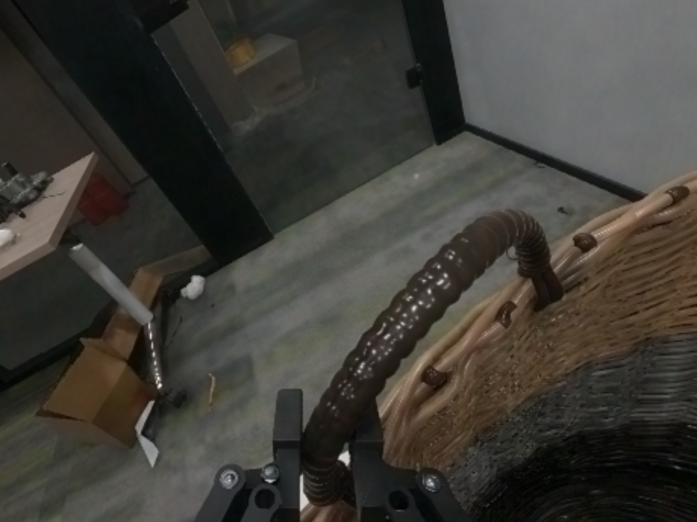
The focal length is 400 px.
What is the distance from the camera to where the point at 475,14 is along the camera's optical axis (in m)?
1.49

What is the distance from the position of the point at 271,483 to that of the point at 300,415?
0.02 metres

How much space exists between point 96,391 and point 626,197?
172.4 centimetres

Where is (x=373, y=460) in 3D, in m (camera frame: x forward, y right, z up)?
(0.109, 0.005, -0.054)

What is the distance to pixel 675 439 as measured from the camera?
359 mm

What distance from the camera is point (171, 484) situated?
1.10m

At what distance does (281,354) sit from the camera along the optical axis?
1324 mm

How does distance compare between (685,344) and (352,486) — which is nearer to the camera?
(352,486)

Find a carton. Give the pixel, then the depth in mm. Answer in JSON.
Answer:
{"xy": [106, 394], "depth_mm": 1170}

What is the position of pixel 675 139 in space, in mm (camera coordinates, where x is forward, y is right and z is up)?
(1111, 794, 302)

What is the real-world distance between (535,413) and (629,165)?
123.7cm

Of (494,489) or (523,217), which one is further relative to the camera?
(494,489)

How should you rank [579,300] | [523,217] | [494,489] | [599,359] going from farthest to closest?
[494,489] → [599,359] → [579,300] → [523,217]

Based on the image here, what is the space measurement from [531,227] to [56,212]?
1.22m

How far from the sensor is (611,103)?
121.0 cm

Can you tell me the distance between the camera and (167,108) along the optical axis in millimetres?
1384

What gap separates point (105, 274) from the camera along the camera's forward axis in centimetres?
125.4

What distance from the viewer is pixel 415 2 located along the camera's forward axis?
1554mm
